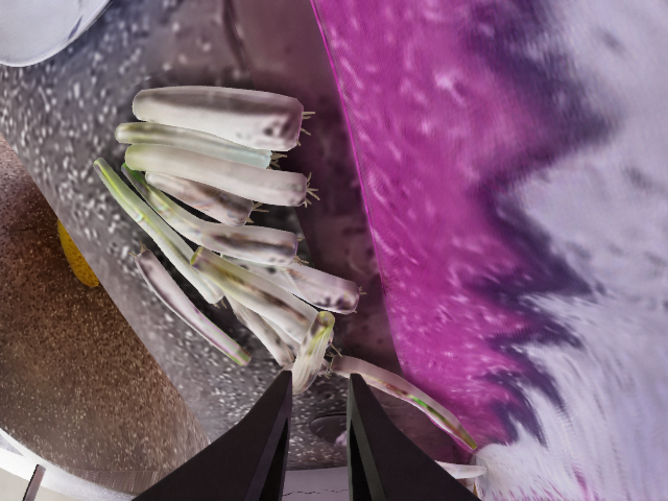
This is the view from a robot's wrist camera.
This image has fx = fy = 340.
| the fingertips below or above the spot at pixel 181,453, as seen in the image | above |
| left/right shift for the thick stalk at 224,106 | left 2.6 centimeters |
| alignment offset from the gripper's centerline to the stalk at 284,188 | left 1.1 centimeters, up 5.8 centimeters |
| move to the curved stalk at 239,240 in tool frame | left 2.8 centimeters, up 4.0 centimeters, forward 2.7 centimeters |
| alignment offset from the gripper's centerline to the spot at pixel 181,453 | left 16.6 centimeters, down 24.9 centimeters |
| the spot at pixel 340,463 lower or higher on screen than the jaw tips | lower |
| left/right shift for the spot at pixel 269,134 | left 1.3 centimeters |
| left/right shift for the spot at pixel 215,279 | left 3.6 centimeters |
